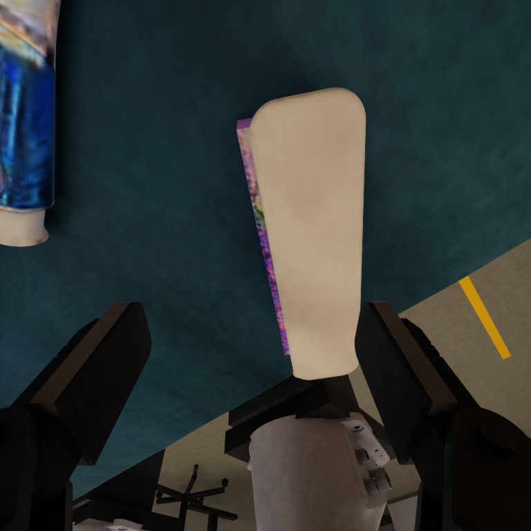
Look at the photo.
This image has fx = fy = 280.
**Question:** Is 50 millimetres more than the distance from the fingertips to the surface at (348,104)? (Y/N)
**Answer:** N

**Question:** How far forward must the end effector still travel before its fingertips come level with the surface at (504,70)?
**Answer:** In the pointing direction, the distance still to close between the jaws and the surface at (504,70) is 131 millimetres.

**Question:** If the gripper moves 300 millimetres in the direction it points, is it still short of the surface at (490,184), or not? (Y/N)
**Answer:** N

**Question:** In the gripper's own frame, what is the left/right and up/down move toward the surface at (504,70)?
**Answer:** Before approaching the surface at (504,70), the arm must first move 150 millimetres to the right and 87 millimetres up.

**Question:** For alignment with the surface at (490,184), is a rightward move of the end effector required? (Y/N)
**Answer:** Y

